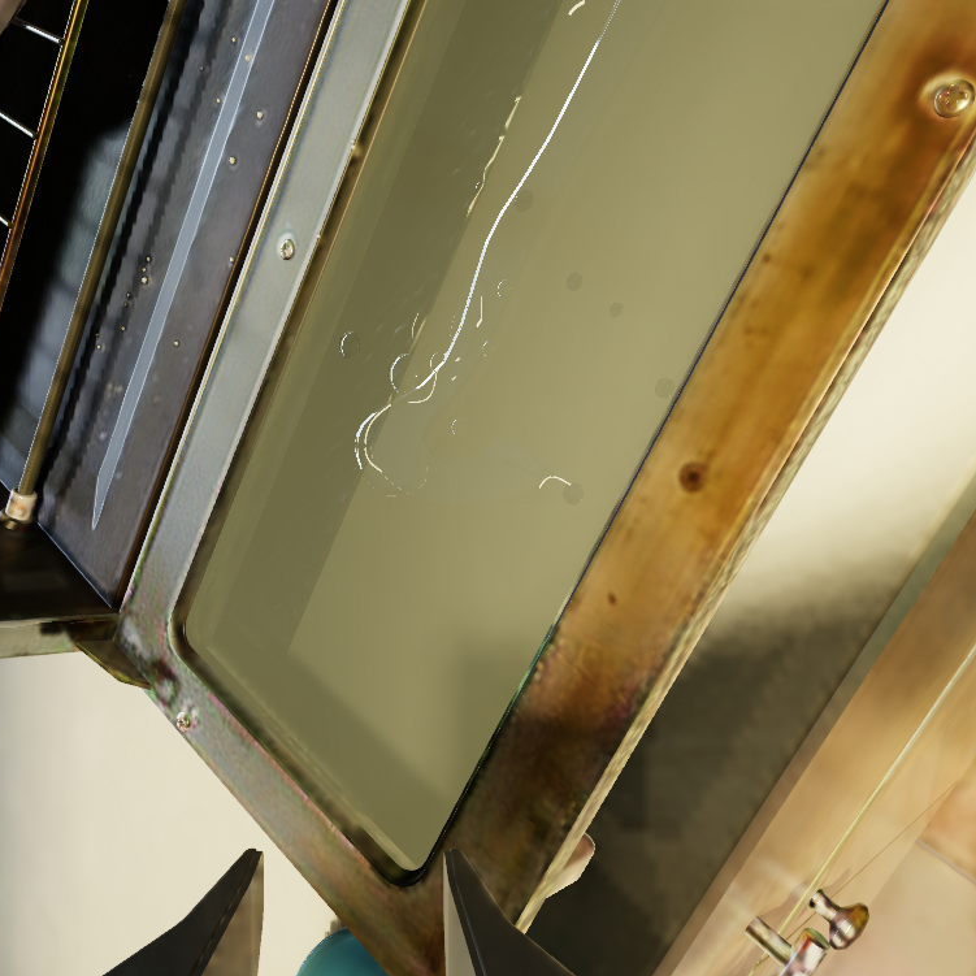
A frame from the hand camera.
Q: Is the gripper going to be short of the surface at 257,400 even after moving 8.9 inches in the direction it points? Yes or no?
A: No
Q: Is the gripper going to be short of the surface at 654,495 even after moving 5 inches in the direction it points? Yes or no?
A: No
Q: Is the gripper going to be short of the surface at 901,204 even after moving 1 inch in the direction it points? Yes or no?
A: Yes
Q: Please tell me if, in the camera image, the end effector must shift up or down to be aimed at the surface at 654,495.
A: Up, toward the surface at 654,495.
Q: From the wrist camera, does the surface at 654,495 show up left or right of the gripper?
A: Pretty sure it's right.
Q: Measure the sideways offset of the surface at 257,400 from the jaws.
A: 1.6 inches to the left.
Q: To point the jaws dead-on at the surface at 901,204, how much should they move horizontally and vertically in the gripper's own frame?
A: You'd go 4.5 inches to the right and 4.9 inches up.
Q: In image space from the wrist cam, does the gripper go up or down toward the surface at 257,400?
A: Up, in the camera frame.
